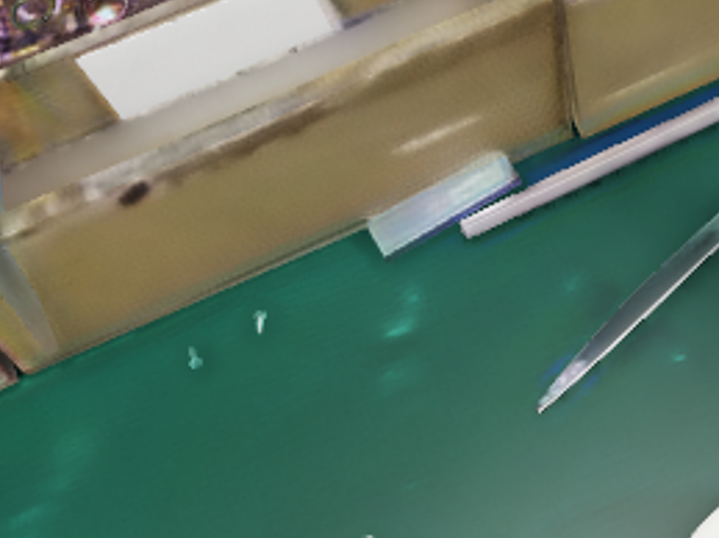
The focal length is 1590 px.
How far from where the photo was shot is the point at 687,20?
0.505m

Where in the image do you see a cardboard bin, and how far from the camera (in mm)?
[273,137], 490 mm

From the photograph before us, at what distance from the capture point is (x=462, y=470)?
0.492 m

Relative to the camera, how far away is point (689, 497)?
473 mm

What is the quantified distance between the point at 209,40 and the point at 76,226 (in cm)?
9.2

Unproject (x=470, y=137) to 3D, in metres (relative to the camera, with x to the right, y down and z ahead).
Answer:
(0.036, -0.043, 0.518)

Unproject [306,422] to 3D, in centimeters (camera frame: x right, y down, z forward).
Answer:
(-1.6, 4.9, 51.0)

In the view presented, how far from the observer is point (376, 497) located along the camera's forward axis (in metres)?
0.494

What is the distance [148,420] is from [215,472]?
3.0cm

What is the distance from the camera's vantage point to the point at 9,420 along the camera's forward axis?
53.2 cm

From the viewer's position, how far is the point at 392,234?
1.725 ft

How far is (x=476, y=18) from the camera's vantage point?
19.18 inches

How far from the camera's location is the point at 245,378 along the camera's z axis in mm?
521

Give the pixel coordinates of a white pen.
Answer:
(487, 220)

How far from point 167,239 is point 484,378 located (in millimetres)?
108
